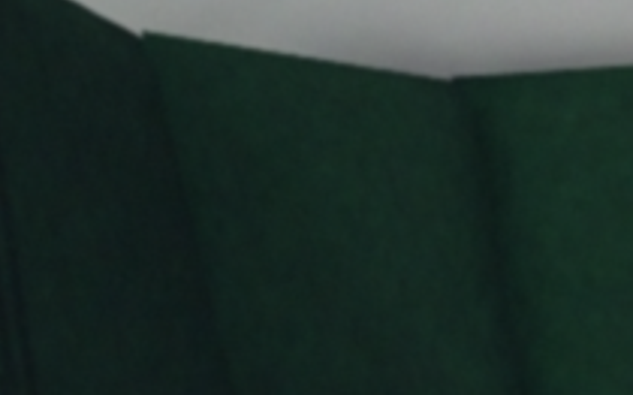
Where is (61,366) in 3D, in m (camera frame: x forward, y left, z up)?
(0.154, 0.028, -0.018)

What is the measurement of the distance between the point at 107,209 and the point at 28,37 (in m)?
0.023

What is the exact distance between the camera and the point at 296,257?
21.0 centimetres

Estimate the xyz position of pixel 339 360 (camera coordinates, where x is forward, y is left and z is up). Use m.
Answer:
(0.212, -0.003, -0.024)

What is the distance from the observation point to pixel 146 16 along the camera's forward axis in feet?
0.874

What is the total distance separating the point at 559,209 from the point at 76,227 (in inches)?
4.20

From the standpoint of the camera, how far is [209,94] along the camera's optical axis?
20.4 cm

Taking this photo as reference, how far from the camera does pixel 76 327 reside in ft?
0.524

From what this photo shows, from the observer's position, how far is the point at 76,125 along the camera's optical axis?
17.3 centimetres

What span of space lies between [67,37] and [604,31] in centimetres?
11.6

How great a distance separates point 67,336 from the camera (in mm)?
157

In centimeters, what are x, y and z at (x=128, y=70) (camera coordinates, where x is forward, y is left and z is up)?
(19.1, 2.5, 1.7)

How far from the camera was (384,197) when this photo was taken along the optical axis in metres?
0.228

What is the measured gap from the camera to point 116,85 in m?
0.186

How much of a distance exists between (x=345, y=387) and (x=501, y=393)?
0.038 metres

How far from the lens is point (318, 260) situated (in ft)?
0.700
